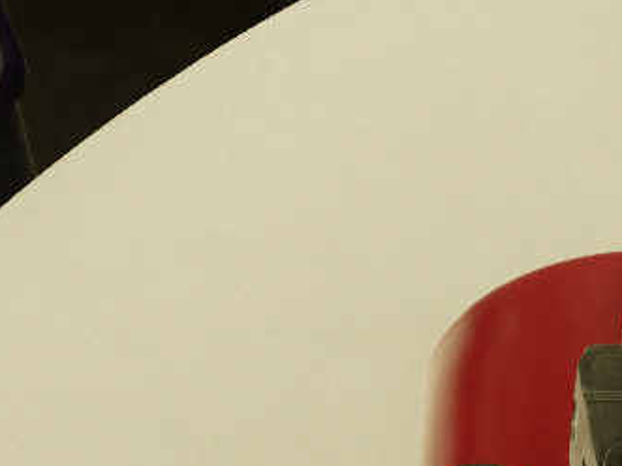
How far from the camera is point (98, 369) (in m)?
0.320

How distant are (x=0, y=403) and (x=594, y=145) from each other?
0.172 m

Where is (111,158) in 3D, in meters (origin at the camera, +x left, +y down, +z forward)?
(0.054, -0.020, 0.358)

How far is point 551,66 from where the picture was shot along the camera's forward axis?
0.371 metres

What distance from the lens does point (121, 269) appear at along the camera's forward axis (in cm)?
33.7

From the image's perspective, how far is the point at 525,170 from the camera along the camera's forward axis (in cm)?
35.0

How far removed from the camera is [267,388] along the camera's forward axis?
1.031 ft

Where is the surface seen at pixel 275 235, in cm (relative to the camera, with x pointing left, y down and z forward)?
(0.9, 0.1, 34.1)

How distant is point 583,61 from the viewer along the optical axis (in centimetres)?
37.2

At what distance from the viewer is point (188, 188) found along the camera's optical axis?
0.351 metres

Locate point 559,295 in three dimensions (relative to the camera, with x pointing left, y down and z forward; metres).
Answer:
(-0.041, 0.010, 0.208)

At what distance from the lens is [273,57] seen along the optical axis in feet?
1.238

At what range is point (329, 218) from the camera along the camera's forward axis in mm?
343
